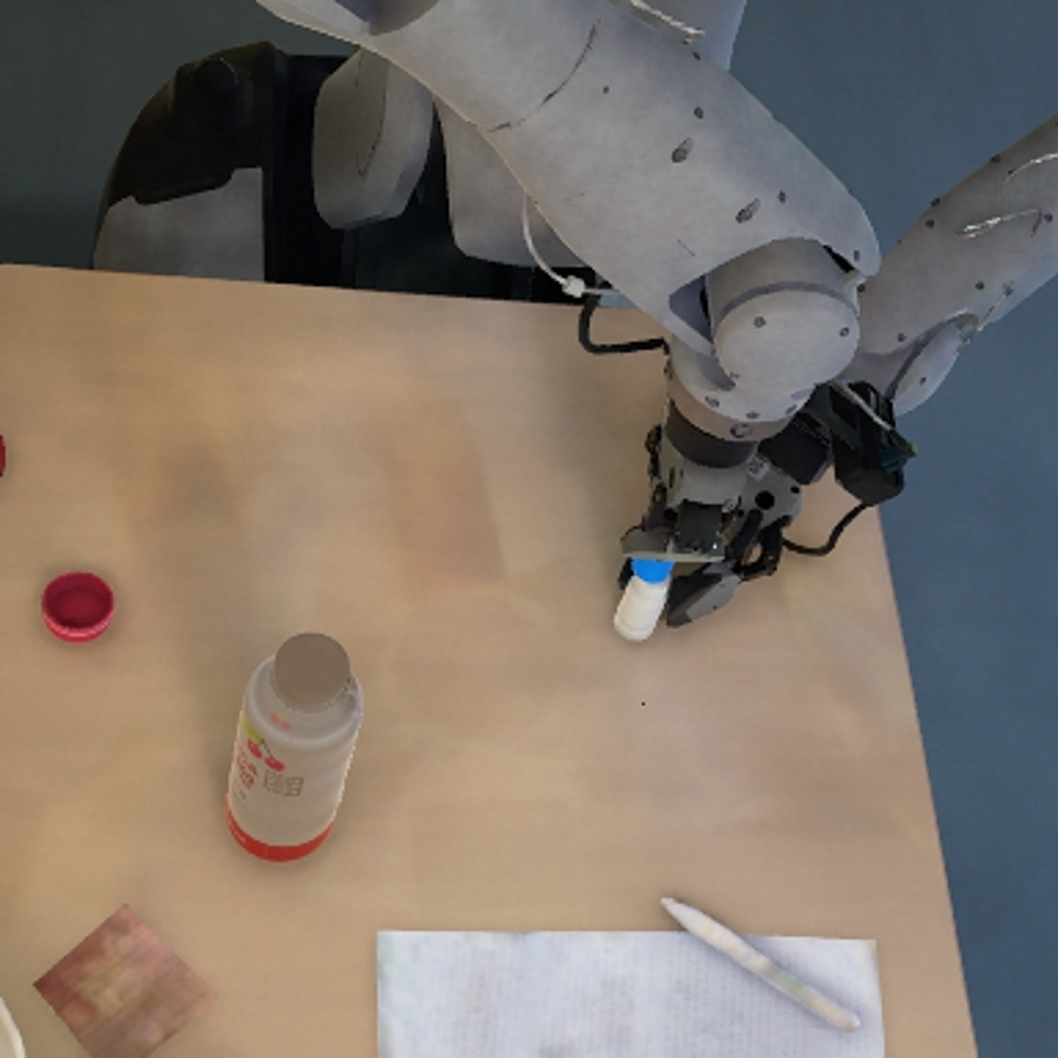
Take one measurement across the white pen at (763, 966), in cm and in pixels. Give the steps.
Actual size ≈ 13.6 cm
Opposite edges: (661, 898), (856, 1027)
Size in pixels = √((856 - 661)² + (1027 - 898)²) = 234 px
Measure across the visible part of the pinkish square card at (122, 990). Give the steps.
Actual size ≈ 7.3 cm
Opposite edges: (81, 942), (167, 1041)
Size in pixels = √((167 - 81)² + (1041 - 942)²) = 131 px
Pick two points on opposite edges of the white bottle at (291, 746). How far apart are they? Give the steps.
Actual size ≈ 6.0 cm
Opposite edges: (237, 733), (349, 761)
Size in pixels = √((349 - 237)² + (761 - 733)²) = 115 px
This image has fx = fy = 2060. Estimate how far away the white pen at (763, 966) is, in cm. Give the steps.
Depth = focal length · actual size / size in pixels = 2060 · 13.6 / 234 = 119.7 cm
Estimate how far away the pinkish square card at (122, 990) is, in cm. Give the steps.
Depth = focal length · actual size / size in pixels = 2060 · 7.3 / 131 = 114.8 cm
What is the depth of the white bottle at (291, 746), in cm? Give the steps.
Depth = focal length · actual size / size in pixels = 2060 · 6.0 / 115 = 107.5 cm
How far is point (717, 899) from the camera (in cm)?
124.3
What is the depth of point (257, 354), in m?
1.373
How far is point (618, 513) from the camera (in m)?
1.379
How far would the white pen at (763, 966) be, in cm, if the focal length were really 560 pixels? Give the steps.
Depth = focal length · actual size / size in pixels = 560 · 13.6 / 234 = 32.5 cm
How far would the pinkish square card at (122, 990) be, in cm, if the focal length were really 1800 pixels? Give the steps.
Depth = focal length · actual size / size in pixels = 1800 · 7.3 / 131 = 100.3 cm
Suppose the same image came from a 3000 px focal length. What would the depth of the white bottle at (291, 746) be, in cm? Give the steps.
Depth = focal length · actual size / size in pixels = 3000 · 6.0 / 115 = 156.5 cm
